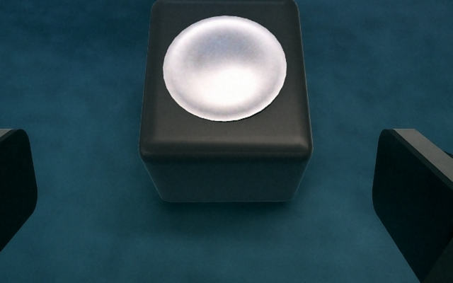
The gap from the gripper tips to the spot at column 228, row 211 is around 8 centimeters.
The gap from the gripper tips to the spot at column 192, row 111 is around 3 centimeters.
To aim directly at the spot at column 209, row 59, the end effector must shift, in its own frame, up.
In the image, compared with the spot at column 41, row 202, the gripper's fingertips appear higher.
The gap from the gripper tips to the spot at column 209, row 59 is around 5 centimeters.
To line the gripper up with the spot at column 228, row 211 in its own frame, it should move 1 centimeter right and 5 centimeters down.
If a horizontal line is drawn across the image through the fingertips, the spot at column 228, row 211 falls below it.
